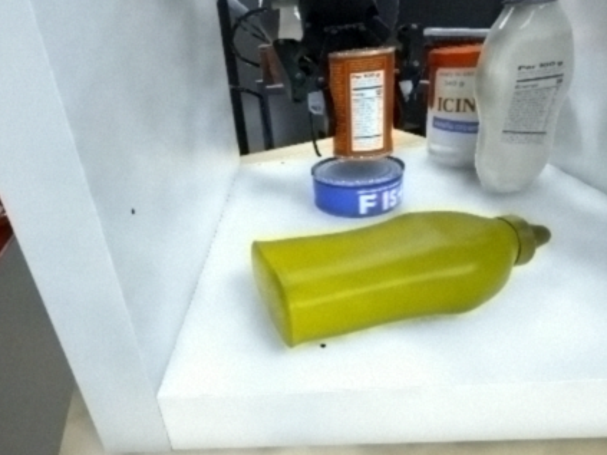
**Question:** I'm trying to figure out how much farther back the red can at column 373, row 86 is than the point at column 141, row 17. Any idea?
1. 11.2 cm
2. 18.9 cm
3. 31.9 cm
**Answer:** 1.

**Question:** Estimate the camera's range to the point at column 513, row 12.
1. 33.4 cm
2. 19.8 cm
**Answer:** 1.

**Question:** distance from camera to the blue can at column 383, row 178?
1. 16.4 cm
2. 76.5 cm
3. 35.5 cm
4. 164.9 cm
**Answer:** 3.

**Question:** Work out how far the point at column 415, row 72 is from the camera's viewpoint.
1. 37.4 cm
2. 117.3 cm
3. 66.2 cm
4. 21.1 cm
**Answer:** 1.

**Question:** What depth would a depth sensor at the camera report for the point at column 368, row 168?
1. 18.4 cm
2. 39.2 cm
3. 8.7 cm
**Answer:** 2.

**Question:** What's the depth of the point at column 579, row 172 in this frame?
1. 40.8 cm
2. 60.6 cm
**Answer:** 1.

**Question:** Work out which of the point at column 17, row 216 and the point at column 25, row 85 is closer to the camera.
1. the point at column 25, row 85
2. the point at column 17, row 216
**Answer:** 1.

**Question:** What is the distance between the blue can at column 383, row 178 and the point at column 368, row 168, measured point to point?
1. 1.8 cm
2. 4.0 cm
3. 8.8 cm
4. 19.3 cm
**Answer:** 2.

